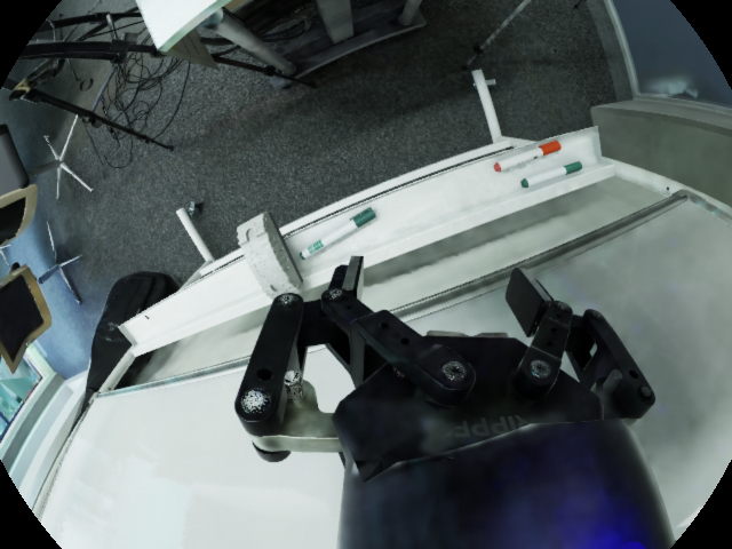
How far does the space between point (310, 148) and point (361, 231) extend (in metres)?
0.696

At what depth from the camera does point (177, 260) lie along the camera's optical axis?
1211mm

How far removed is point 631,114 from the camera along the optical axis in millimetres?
612

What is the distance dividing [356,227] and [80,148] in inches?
67.58

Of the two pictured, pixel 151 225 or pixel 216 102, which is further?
pixel 151 225

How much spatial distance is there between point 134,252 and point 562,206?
203.6cm

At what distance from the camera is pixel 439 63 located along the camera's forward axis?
0.819 m

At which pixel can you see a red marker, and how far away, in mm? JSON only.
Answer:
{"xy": [501, 166], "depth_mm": 386}

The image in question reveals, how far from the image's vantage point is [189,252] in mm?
1191

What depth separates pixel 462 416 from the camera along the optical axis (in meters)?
0.063

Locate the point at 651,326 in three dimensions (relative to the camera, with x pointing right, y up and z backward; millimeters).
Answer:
(212, -39, -130)

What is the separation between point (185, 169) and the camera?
99.6 centimetres

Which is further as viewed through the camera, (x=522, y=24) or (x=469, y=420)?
(x=522, y=24)

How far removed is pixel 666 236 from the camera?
17.4 centimetres

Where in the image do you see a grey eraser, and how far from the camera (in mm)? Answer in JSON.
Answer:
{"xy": [268, 236], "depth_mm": 403}

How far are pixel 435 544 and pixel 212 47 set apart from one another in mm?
1336

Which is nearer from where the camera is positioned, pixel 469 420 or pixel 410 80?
pixel 469 420

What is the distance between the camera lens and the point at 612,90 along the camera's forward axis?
771 mm

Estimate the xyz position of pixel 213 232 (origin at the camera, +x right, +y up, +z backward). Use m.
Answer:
(-0.694, 0.190, -1.146)

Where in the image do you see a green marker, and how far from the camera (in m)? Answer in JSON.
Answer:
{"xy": [304, 253], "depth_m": 0.462}
